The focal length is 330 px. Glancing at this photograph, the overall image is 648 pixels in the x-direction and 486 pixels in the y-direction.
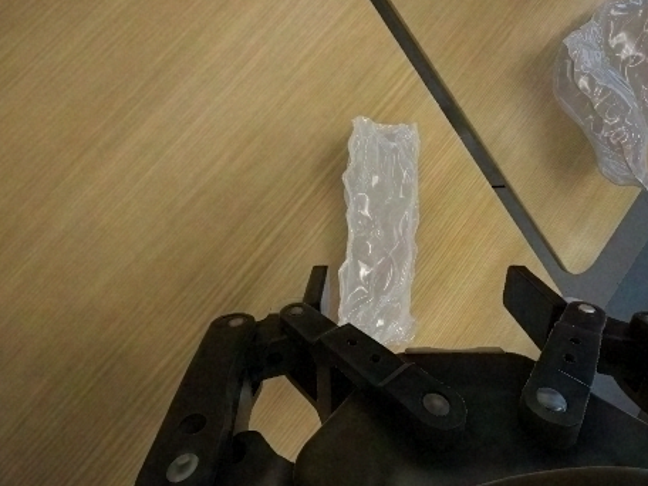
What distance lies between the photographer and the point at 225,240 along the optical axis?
23.9 centimetres

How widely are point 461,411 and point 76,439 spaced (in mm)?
269

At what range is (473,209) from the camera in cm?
31.3

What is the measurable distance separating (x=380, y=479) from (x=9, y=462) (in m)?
0.27

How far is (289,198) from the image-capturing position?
24.7 cm

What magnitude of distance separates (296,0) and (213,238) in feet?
0.54

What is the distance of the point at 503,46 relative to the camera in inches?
11.14

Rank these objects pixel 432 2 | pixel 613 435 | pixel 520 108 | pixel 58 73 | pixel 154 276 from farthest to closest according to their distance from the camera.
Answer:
1. pixel 520 108
2. pixel 432 2
3. pixel 154 276
4. pixel 58 73
5. pixel 613 435

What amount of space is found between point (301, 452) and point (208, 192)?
0.19 meters

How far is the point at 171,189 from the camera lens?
0.725 ft

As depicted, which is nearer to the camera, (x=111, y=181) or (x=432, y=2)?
(x=111, y=181)

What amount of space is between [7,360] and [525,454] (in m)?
0.27

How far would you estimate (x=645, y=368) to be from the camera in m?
0.09

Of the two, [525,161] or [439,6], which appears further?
[525,161]

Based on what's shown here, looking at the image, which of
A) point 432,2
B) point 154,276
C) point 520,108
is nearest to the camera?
point 154,276

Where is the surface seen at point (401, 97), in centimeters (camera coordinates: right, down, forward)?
(6.5, -11.8, 26.0)

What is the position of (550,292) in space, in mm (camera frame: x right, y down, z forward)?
(90, 19, 118)

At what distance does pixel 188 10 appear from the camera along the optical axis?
0.665 ft

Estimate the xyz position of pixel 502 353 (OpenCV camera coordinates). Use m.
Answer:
(0.053, 0.032, 0.089)

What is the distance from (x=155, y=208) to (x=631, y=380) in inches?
9.83

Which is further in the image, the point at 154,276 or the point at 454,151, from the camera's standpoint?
the point at 454,151

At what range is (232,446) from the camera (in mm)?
76

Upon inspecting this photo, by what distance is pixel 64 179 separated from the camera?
203mm
